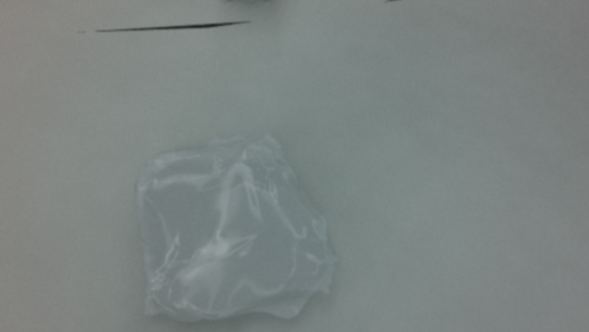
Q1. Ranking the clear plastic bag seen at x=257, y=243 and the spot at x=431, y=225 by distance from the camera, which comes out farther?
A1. the spot at x=431, y=225

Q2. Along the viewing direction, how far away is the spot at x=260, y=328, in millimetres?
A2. 281 millimeters

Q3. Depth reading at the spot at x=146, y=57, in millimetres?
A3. 496 millimeters

